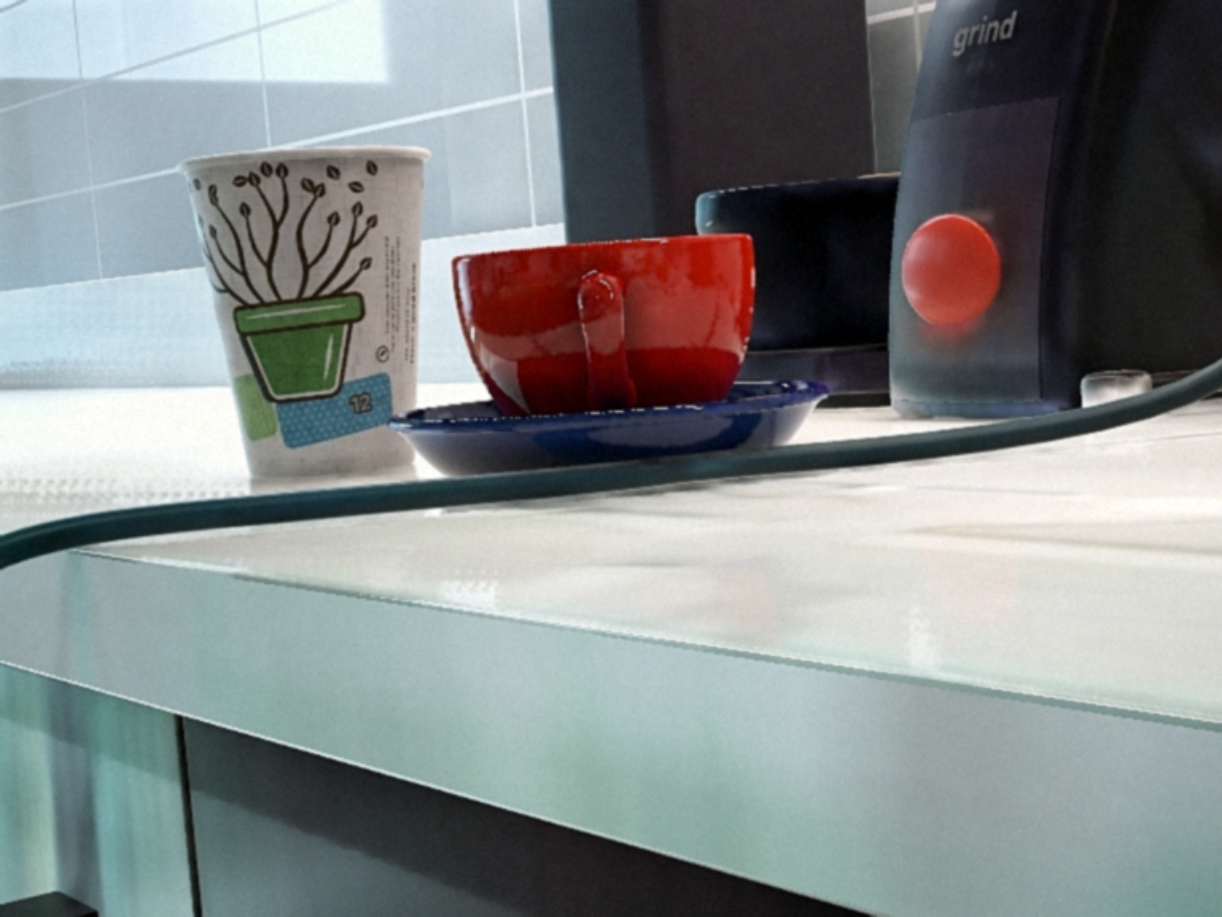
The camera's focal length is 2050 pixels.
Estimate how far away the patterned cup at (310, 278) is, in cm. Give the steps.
Actual size ≈ 11.3 cm
Endpoints: (303, 148), (323, 474)
Size in pixels = sqrt((323 - 303)^2 + (474 - 148)^2) = 327 px
Depth = focal length * actual size / size in pixels = 2050 * 11.3 / 327 = 70.8 cm
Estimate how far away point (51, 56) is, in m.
2.110
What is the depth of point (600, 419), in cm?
56.8
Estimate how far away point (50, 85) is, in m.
2.121
